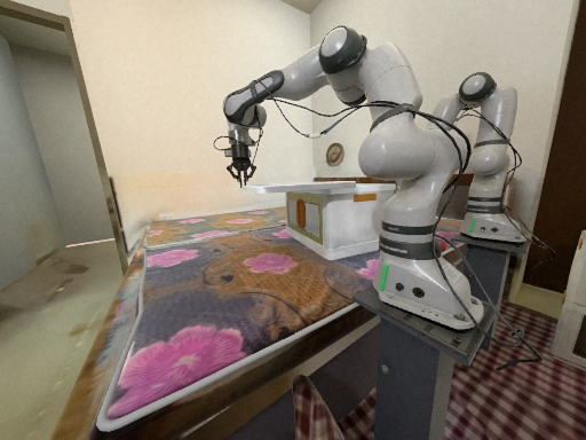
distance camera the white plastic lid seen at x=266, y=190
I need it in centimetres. 56.4 cm
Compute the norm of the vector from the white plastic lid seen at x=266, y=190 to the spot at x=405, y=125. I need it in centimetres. 36.9 cm
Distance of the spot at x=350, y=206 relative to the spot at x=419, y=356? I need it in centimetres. 49.9 cm
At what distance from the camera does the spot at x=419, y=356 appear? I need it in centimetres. 44.1 cm
